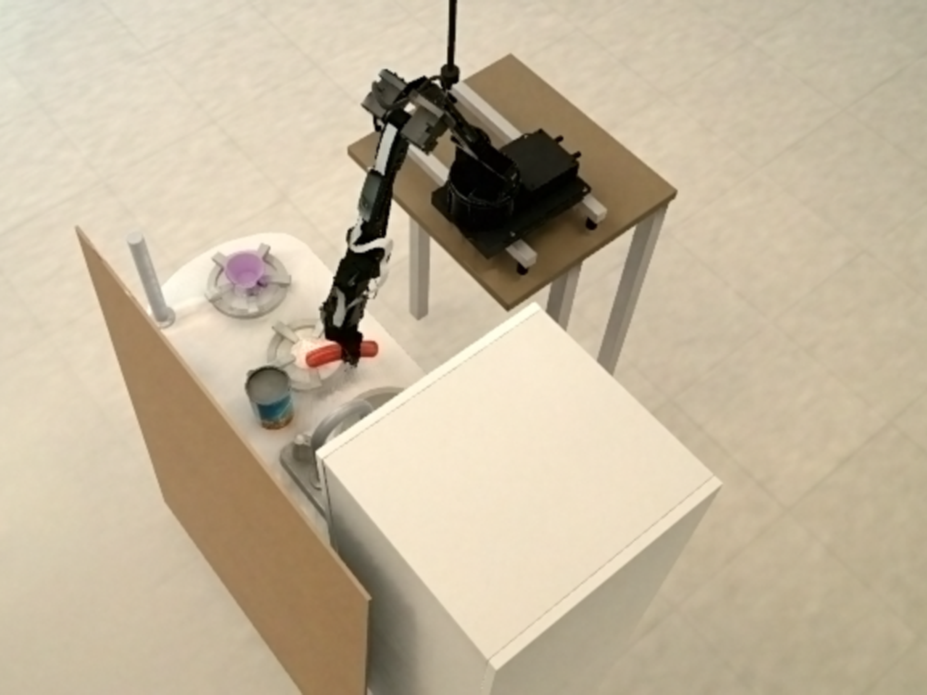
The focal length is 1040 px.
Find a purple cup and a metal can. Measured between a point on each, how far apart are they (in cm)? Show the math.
Purple cup: pixel (242, 275), depth ≈ 165.1 cm
Metal can: pixel (277, 388), depth ≈ 147.3 cm
Difference in the image plane ≈ 18.9 cm
Depth difference = 165.1 − 147.3 = 17.8 cm
Straight-line distance = √(difference in the image plane² + depth difference²) = √(18.9² + 17.8²) = 26.0 cm
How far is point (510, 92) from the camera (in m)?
1.75
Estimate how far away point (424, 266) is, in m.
2.07
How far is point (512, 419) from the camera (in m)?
1.11
